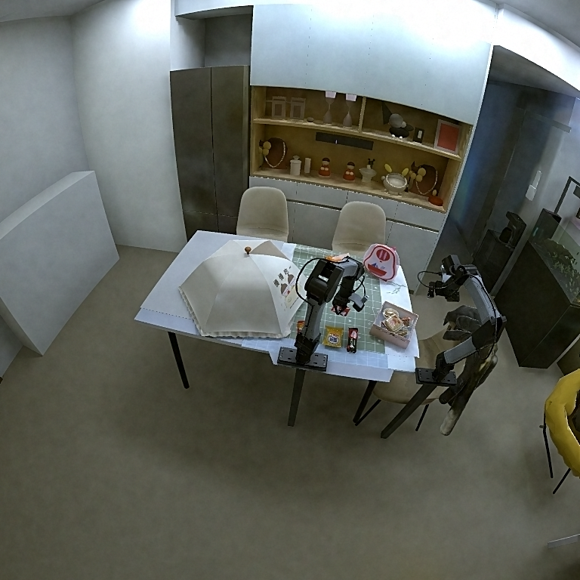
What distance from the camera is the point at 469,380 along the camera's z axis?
48.16 inches

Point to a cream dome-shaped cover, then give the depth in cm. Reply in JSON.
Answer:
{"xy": [234, 301], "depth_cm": 127.0}

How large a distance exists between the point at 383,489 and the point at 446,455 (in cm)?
52.3

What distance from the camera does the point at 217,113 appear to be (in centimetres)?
191.4

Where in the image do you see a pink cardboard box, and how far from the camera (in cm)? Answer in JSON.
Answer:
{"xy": [402, 344], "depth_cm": 128.2}

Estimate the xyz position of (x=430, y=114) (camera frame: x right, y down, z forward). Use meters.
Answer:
(1.137, -1.418, 1.861)

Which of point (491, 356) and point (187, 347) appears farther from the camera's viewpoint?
point (187, 347)

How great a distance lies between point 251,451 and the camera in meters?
1.577

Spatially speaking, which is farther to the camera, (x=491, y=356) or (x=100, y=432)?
(x=100, y=432)

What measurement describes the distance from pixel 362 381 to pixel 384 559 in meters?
1.259

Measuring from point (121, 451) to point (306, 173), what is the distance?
8.389ft

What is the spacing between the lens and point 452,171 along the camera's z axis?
1956mm

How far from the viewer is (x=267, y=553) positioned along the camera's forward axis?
3.651ft

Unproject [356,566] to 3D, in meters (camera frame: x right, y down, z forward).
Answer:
(0.363, 1.522, 1.055)

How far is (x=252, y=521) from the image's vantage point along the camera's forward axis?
125.4cm

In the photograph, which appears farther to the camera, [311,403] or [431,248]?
[431,248]

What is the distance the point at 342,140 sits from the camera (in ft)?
7.228

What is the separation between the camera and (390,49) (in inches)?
55.13

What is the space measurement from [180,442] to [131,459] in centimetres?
35.6
